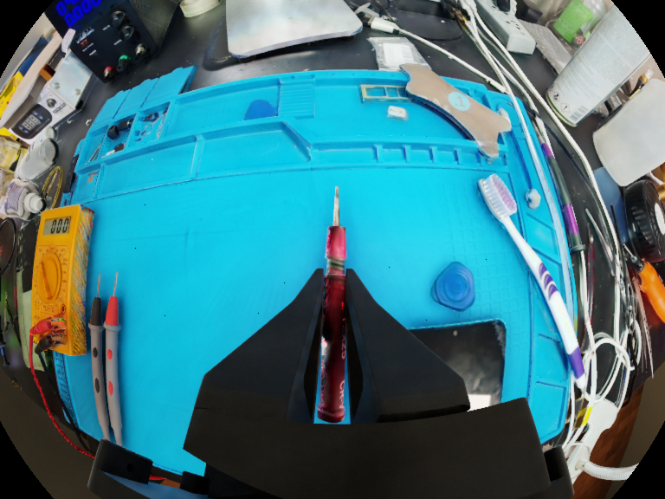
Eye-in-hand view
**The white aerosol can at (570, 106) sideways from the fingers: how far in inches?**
Right 9.2 in

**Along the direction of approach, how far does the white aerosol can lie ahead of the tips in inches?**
Approximately 4.7 in

